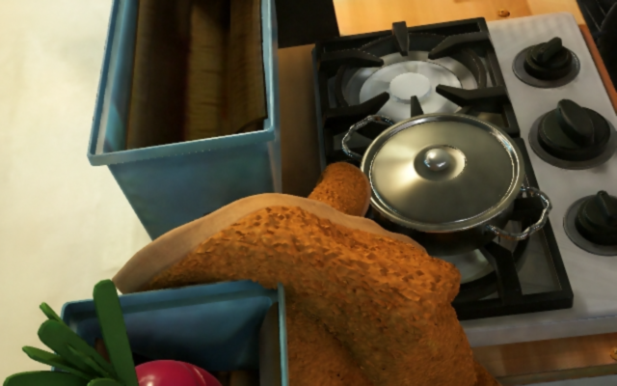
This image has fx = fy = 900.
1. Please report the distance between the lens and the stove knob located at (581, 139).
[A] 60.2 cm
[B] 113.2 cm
A
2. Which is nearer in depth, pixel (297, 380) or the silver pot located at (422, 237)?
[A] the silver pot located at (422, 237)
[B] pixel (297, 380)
B
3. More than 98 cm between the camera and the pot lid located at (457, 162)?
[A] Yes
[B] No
B
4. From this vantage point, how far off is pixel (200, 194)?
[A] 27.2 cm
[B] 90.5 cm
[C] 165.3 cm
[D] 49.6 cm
D
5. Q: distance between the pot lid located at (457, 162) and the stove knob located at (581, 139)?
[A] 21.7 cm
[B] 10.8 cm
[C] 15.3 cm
B
